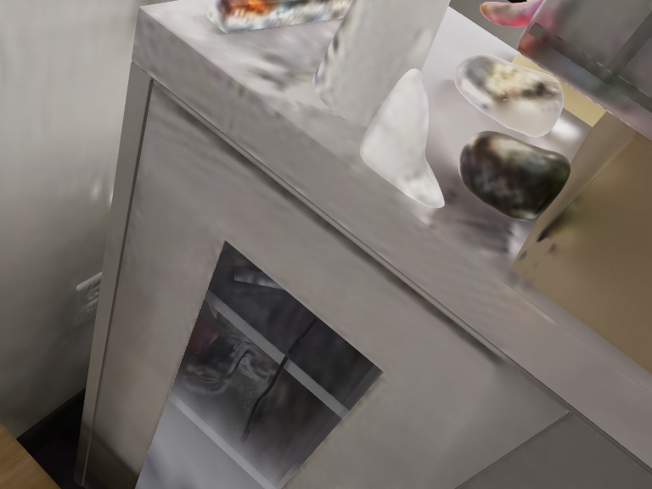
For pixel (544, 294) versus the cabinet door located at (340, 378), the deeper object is the cabinet door located at (340, 378).
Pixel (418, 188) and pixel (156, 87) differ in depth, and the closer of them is pixel (418, 188).
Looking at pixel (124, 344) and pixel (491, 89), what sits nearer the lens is pixel (491, 89).
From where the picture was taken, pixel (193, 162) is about 48.3 centimeters away.
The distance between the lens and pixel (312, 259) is 45.9 centimeters.
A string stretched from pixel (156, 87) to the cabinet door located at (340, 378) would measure 31.4 centimeters.
